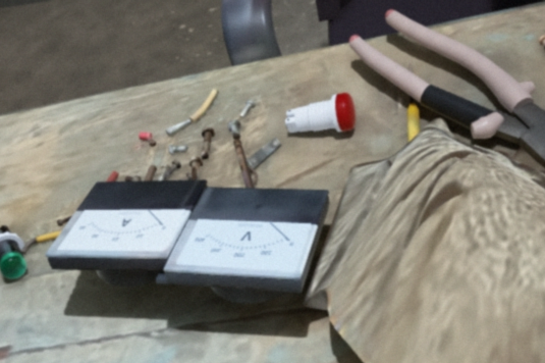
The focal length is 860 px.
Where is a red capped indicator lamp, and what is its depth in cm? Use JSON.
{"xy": [335, 113], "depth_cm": 61.8}
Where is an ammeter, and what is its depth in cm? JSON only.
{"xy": [104, 243], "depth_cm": 55.7}
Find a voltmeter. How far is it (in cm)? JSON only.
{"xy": [266, 246], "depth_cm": 52.7}
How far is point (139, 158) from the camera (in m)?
0.683
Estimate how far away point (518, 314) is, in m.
0.451
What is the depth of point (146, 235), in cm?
55.4
